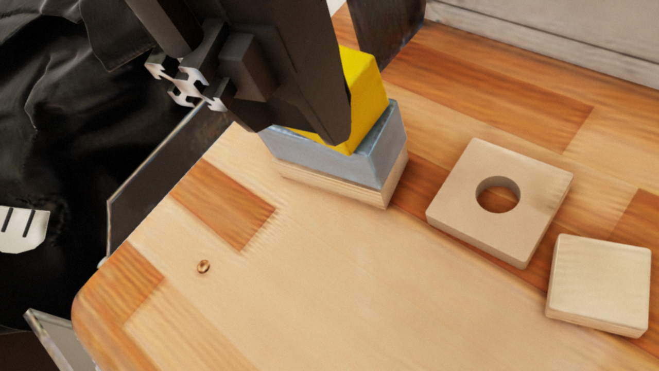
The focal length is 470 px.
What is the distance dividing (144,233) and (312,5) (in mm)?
207

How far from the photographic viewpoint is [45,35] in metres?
0.393

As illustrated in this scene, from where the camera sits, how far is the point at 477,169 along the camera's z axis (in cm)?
20.3

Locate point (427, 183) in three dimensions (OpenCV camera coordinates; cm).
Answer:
(4.5, -0.1, 21.8)

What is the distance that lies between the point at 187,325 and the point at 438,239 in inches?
4.79

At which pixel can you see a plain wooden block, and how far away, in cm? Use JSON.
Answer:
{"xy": [574, 295], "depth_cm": 16.3}

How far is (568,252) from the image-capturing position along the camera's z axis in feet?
0.559

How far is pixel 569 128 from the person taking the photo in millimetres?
211

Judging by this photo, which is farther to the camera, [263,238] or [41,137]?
[41,137]

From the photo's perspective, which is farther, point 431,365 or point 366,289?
point 366,289

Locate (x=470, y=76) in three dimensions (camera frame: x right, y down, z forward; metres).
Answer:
(0.073, -0.056, 0.241)

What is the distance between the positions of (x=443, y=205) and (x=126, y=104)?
0.276m

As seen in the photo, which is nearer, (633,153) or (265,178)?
(633,153)

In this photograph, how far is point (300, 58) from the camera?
0.251ft

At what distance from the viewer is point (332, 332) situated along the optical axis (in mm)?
196

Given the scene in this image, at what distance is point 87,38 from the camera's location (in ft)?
1.185

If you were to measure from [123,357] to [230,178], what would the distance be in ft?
0.329

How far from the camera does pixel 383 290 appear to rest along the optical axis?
19.9 centimetres
